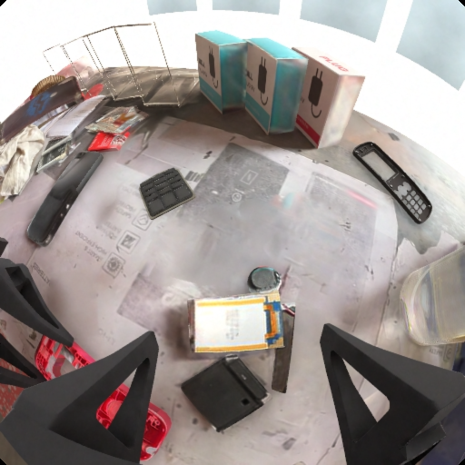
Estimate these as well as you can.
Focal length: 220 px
[request] Is the teal product box at (227, 55) less than 40 cm from where the fingers end?
[reply] Yes
[request] the move, not forward, that aims the claw at the phone back cover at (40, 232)?
[reply] 19.6 cm to the left, then 3.5 cm up
[request] Am I, at my fingertips, closer than 60 cm to the clear box at (160, 83)?
[reply] Yes
[request] Would the gripper still be short of the phone back cover after advancing 17 cm in the direction it points?
[reply] No
[request] Where do I need to move, side to side and up and down, to be pointing at the point at (303, 133)?
[reply] 7.7 cm to the right, then 12.1 cm up
[request] how much do i slide the jaws over and up or down so they're lined up on the point at (262, 121)
[reply] 3.0 cm to the right, then 13.2 cm up
[request] Quick one: fingertip distance to the point at (245, 321)?
[reply] 3.4 cm
